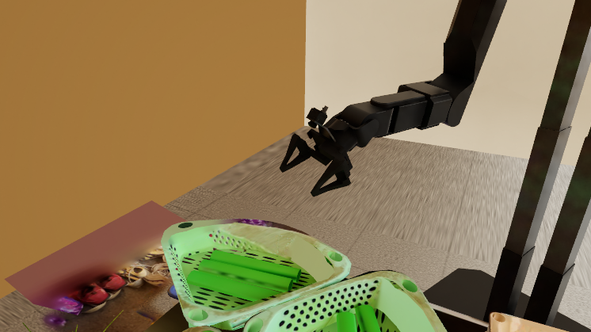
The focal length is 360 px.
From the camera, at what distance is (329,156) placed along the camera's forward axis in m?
0.674

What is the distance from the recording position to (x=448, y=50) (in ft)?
2.848

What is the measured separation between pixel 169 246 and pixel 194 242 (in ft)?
0.230

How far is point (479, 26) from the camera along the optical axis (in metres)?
0.788

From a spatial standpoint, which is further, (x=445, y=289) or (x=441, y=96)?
(x=445, y=289)

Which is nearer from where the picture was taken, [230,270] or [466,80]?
[230,270]

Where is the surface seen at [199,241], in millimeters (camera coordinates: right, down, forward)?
(-212, 166, 785)

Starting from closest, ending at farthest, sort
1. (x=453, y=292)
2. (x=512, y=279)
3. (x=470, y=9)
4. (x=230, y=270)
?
(x=230, y=270) < (x=470, y=9) < (x=512, y=279) < (x=453, y=292)

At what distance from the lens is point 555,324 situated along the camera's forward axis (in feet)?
3.879

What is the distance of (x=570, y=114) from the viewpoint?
83.4cm

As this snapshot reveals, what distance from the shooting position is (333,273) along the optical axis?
644mm

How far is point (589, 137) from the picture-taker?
77.8 cm

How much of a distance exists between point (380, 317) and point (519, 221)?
0.553 m

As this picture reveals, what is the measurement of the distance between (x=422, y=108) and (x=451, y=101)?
0.100m

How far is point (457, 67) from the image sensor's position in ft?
2.876

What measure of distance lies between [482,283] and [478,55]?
93.2 cm

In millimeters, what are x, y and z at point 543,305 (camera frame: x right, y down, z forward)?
(647, 365, 935)
